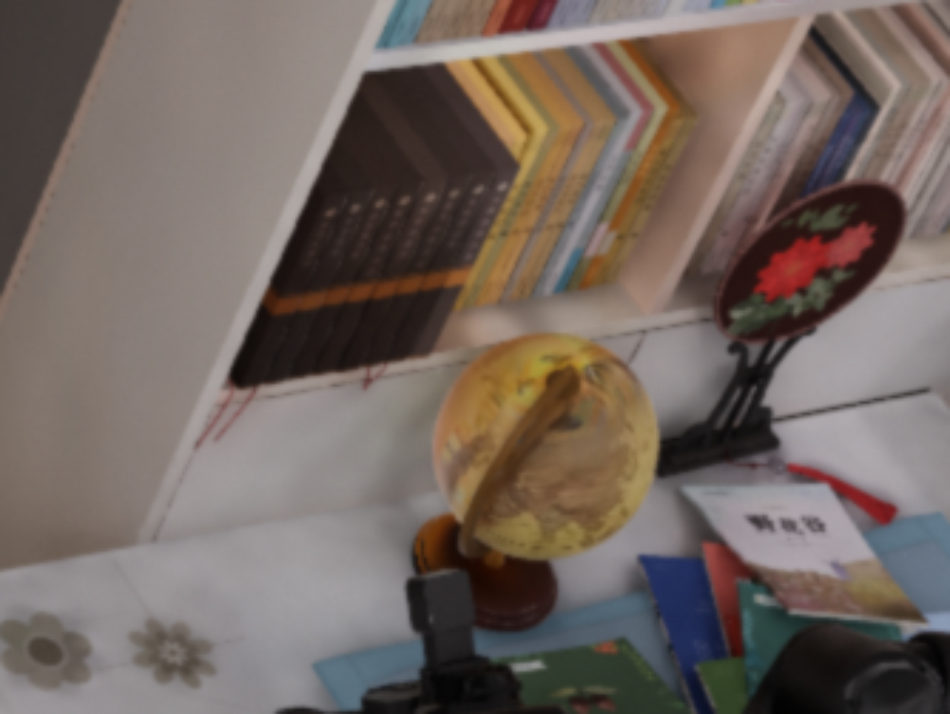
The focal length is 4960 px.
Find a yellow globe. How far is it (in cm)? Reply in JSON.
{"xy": [530, 499], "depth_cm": 435.9}
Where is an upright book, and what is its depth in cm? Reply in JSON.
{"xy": [928, 32], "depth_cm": 472.2}
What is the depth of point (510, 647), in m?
4.476
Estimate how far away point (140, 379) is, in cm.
435.9
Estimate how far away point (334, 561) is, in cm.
448.2
